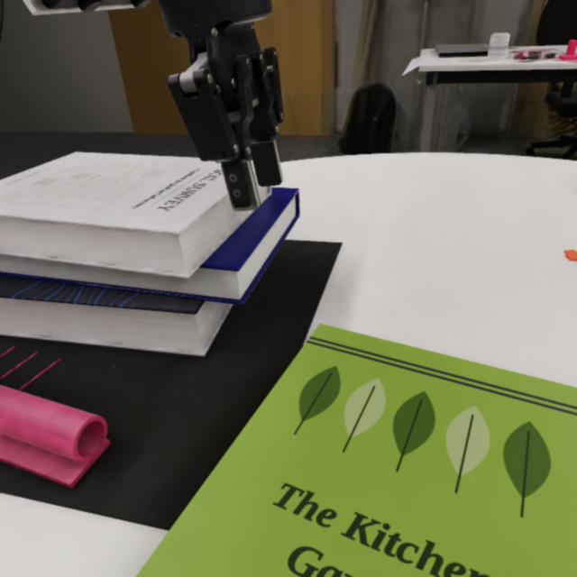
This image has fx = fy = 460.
z offset the point at (335, 276) from the dark blue book at pixel (33, 306):
0.090m
distance from camera to the point at (448, 431):
0.255m
the point at (521, 259) observed depth:
0.505m
depth of the point at (325, 362):
0.308m
